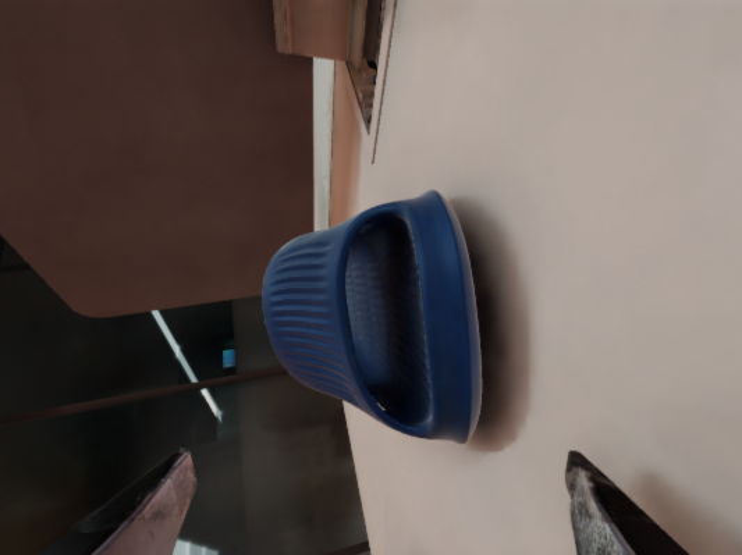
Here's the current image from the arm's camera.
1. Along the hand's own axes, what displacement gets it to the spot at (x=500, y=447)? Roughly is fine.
The TCP reaches the spot at (x=500, y=447) after a tool-frame translation of 4 cm right, 5 cm down and 6 cm forward.
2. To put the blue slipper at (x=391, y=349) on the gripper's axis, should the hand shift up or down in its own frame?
To aim directly at the blue slipper at (x=391, y=349), the end effector must shift, in its own frame, down.
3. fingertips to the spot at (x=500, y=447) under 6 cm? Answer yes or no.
no
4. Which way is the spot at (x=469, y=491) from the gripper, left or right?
In the photo, the spot at (x=469, y=491) is found to the right of the gripper.
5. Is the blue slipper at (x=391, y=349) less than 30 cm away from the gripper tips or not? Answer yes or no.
yes
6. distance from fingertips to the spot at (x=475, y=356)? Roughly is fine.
Distance from the fingertips to the spot at (x=475, y=356): 5 cm.
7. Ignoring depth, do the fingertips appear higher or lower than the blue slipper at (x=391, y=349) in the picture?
In the picture, the fingertips appear lower than the blue slipper at (x=391, y=349).
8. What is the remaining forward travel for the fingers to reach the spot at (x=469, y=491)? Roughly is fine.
Along the gripper's pointing direction, the spot at (x=469, y=491) lies ahead of the fingertips by 8 cm.
